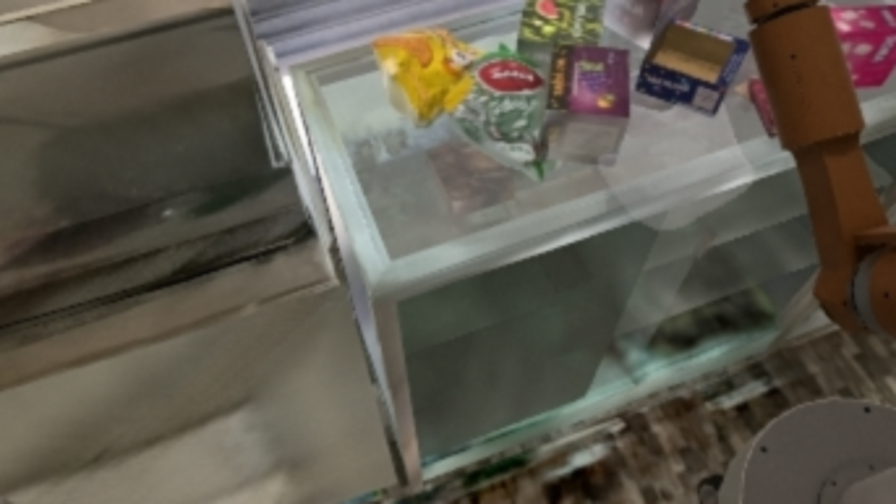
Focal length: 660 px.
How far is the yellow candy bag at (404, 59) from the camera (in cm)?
96.8
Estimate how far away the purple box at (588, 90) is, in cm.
93.4
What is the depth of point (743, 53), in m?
0.956
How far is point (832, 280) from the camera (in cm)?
57.7
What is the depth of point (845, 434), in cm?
134.4
